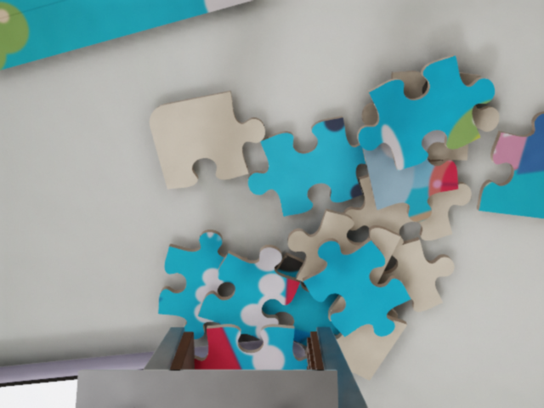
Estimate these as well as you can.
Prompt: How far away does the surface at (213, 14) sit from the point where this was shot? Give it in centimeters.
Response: 17.1 cm

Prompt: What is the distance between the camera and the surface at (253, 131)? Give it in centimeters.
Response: 18.1 cm

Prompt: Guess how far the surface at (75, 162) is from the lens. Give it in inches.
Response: 7.3 in

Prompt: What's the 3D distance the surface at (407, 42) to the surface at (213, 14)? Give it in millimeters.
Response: 59 mm

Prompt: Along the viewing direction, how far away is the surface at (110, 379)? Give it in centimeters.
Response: 5.9 cm

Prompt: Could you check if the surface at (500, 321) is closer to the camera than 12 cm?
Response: no

